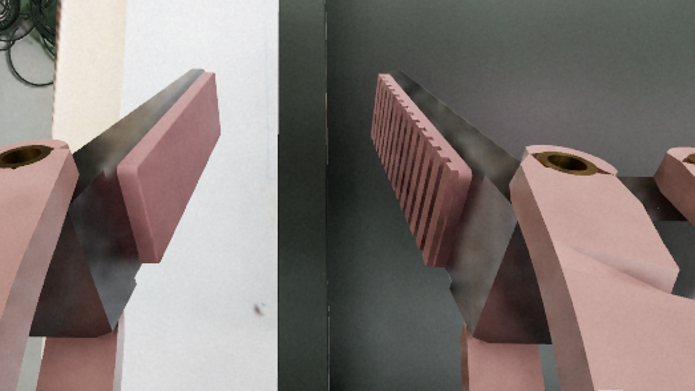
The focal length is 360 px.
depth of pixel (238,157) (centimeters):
28.4
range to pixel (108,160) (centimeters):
4.7
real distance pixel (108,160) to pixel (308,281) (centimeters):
6.7
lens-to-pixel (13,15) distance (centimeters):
91.6
